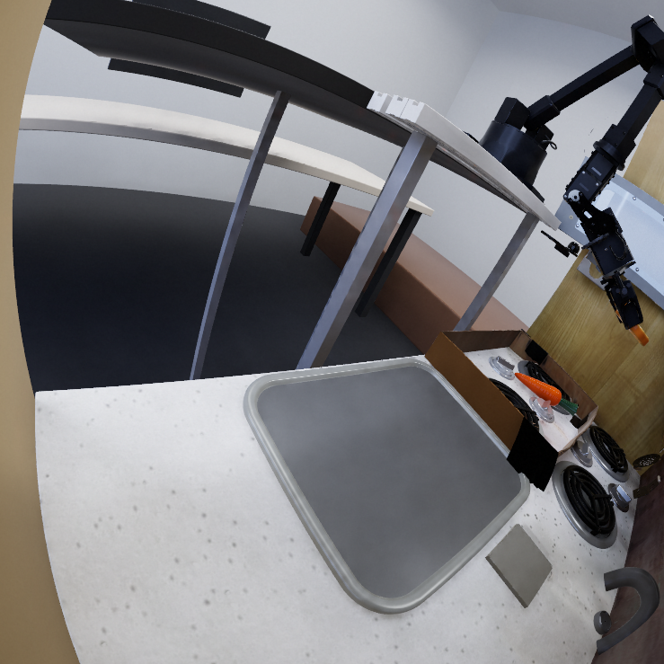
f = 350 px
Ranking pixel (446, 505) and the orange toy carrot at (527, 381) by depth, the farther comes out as the orange toy carrot at (527, 381).
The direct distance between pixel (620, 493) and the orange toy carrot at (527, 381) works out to 24 cm.
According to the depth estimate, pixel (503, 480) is 30 cm from the camera.
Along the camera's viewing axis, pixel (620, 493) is 35 cm out.
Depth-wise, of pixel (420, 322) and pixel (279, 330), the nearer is pixel (279, 330).
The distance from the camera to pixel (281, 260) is 207 cm.
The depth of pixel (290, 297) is 174 cm.
